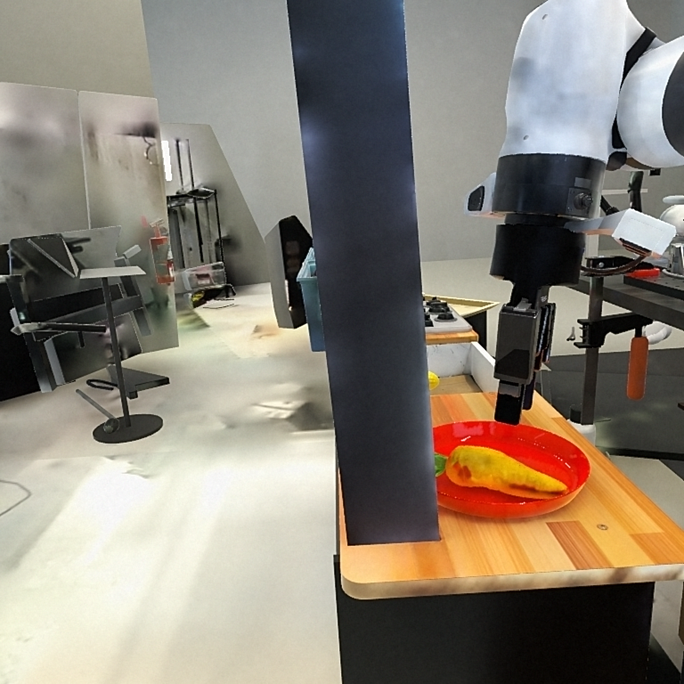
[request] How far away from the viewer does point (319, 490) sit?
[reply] Close to 1.676m.
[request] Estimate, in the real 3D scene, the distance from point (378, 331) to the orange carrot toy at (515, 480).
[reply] Best guess: 0.206m.
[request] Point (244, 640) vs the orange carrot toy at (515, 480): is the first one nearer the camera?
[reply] Nope
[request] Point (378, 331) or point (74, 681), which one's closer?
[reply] Going with point (378, 331).
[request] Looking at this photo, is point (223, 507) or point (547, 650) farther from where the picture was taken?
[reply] Point (223, 507) is further.
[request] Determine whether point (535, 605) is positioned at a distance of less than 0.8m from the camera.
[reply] Yep
